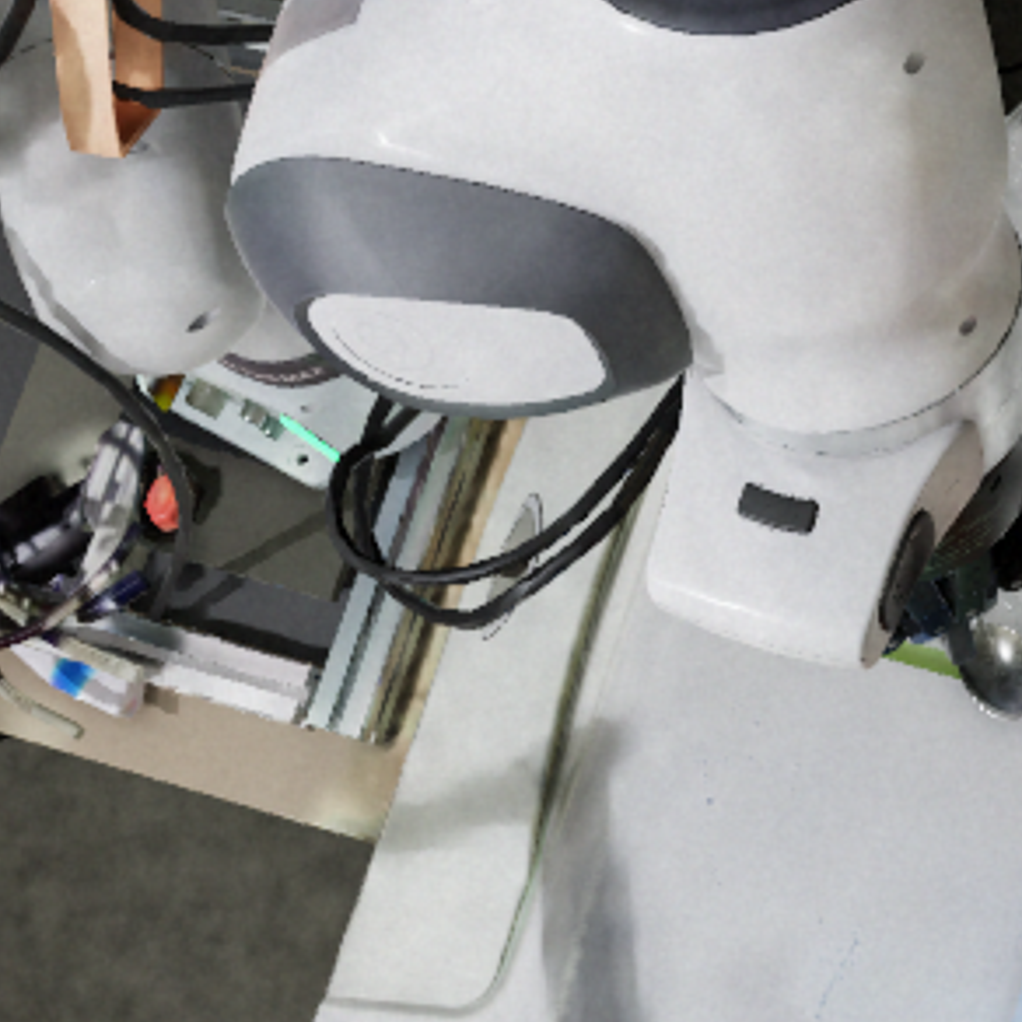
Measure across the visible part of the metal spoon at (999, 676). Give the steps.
Real span ≈ 4.9 cm
Endpoints: (988, 713), (1014, 630)
Span in pixels = sqrt((1014 - 988)^2 + (713 - 630)^2) = 87 px
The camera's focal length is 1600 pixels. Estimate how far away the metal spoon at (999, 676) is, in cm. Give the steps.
Depth = focal length * real span / span in pixels = 1600 * 4.9 / 87 = 90.1 cm
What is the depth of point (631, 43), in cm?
28.9
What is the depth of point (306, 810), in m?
1.049
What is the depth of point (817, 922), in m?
0.870
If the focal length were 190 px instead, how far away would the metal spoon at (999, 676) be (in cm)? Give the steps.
Depth = focal length * real span / span in pixels = 190 * 4.9 / 87 = 10.7 cm
